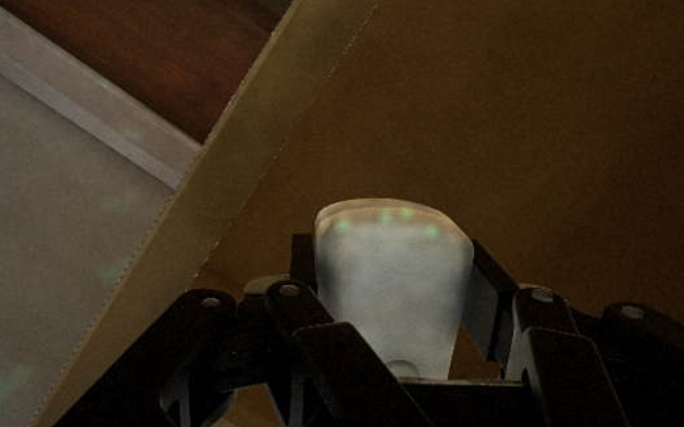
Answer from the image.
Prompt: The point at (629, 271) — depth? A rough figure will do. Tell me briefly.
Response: Estimated at 14 inches.

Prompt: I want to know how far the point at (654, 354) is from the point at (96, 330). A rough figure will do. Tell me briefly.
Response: About 6 inches, straight-line.

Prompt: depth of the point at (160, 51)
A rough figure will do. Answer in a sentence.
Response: I'd say 31 inches.

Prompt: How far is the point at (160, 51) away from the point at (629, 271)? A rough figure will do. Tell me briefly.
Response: Close to 28 inches.

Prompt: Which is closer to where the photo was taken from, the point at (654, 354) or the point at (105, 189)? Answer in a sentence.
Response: The point at (654, 354) is nearer the lens.

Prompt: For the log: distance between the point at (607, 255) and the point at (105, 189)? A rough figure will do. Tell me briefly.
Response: Roughly 19 inches.

